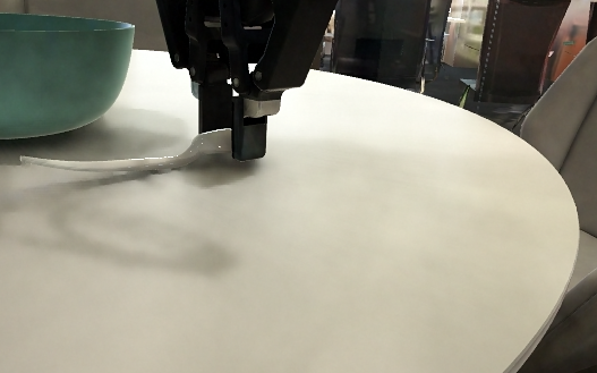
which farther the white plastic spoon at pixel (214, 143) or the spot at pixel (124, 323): the white plastic spoon at pixel (214, 143)
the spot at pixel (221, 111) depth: 33 cm
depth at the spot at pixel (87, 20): 41 cm
